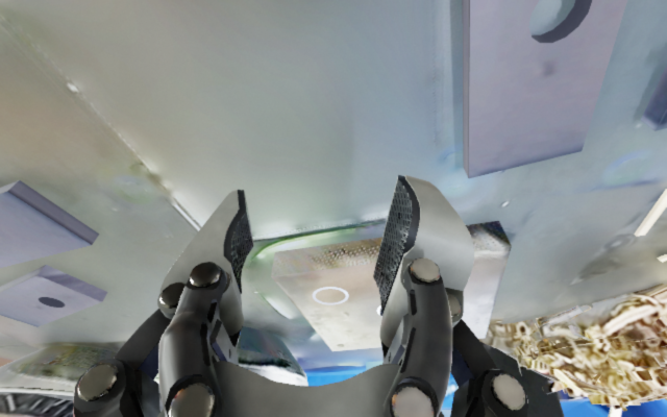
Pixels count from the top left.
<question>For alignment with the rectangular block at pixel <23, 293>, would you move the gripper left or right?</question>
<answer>left</answer>
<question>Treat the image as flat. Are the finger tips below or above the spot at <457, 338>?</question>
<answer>Above</answer>
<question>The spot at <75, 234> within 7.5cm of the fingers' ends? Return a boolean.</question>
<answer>False</answer>
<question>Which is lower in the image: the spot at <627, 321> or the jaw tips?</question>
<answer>The spot at <627, 321></answer>
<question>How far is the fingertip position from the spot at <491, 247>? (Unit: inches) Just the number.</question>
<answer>4.5</answer>
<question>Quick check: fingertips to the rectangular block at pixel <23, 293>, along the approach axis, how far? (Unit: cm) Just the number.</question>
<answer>2.2</answer>
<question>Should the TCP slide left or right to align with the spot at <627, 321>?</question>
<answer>right</answer>
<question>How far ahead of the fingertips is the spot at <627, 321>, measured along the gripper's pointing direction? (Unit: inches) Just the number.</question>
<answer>0.6</answer>
